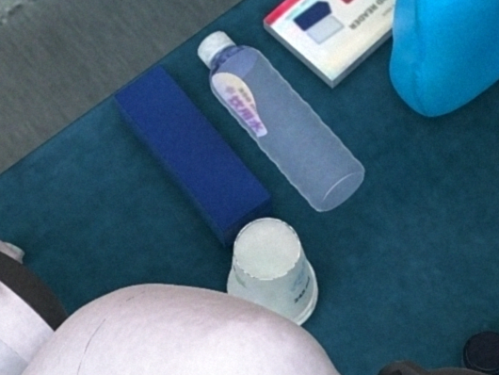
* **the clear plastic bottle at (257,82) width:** 0.2 feet.
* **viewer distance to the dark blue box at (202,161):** 4.9 feet.
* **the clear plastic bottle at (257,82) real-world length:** 0.6 feet.
